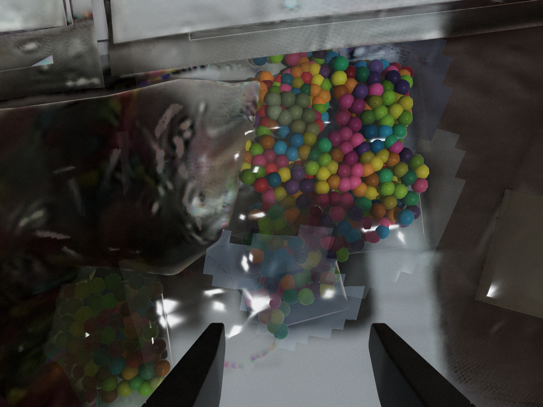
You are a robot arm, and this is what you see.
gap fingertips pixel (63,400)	5 inches
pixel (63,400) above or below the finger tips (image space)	Below
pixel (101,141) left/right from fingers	Left: 3 inches
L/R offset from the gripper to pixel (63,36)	Left: 4 inches
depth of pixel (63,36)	6 inches
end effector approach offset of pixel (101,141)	3 inches
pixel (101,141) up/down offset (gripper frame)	Up: 2 inches
